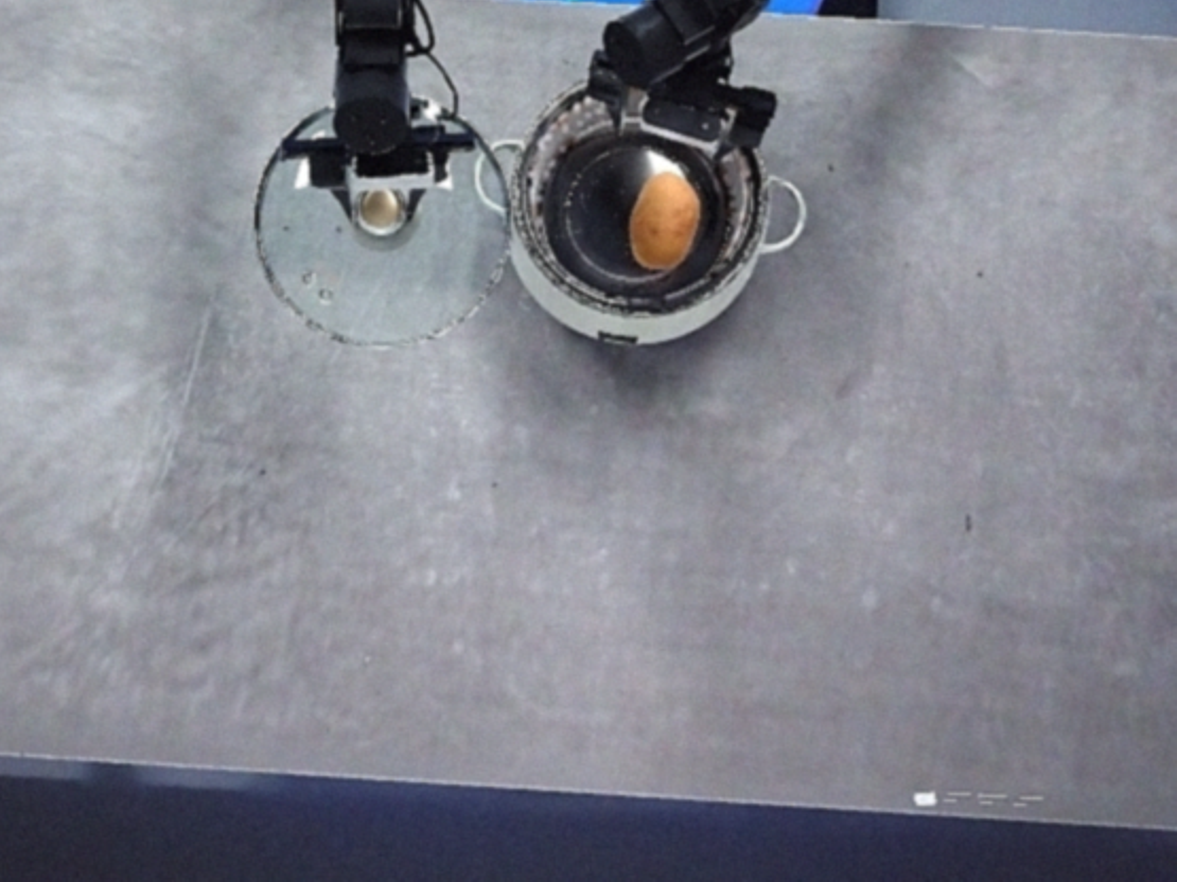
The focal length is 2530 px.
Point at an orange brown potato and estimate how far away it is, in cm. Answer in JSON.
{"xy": [669, 232], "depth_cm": 236.6}
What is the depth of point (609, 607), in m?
2.404
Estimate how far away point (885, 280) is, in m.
2.464
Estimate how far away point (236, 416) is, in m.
2.434
